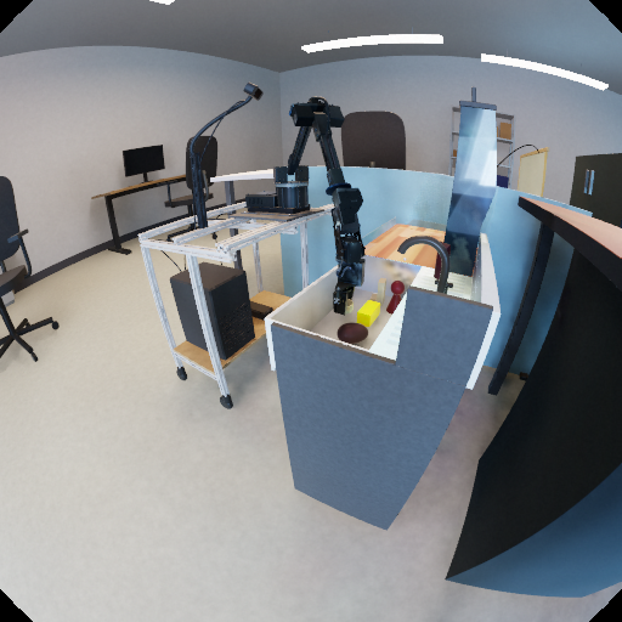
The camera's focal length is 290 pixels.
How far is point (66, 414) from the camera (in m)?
0.829
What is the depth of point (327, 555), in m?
0.509
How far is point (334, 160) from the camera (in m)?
0.496
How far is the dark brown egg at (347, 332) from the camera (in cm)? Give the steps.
Real size ~ 5.6 cm
Edge pixels: (336, 332), (368, 332)
Size in pixels = 368 - 336 = 32 px
Distance from the camera = focal length * real size / size in pixels = 290 * 5.6 / 32 = 50.8 cm
